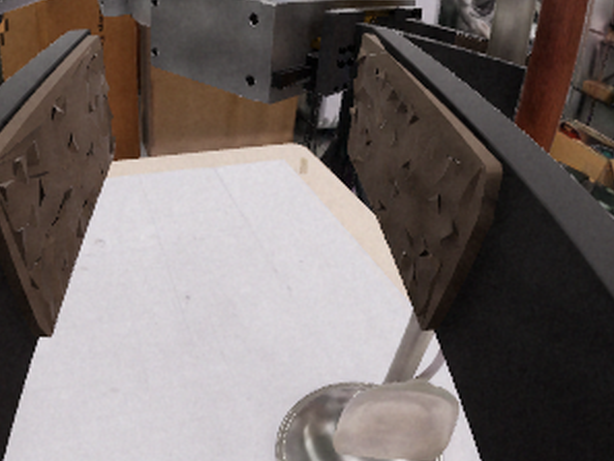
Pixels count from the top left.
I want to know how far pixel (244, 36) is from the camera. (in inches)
6.8 in.

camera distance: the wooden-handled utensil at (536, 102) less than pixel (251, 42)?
Yes.

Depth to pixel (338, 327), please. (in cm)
49.4 cm.

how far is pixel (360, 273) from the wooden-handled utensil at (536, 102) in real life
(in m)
0.446 m.

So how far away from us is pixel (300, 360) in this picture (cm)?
44.9 cm.

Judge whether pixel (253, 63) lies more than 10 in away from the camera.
No.

